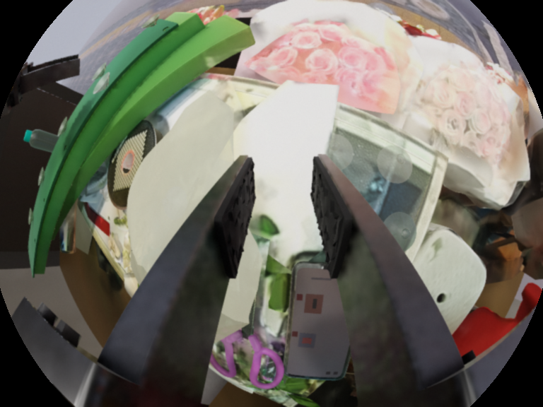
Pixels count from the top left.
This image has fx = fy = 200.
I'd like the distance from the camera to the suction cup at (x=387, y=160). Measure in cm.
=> 17.4cm
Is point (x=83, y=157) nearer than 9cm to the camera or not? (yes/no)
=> no
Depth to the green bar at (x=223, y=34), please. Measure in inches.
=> 8.3in
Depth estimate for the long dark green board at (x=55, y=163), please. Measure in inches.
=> 8.1in
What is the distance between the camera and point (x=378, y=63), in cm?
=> 29.5cm
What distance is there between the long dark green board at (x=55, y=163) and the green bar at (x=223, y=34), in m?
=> 0.386m
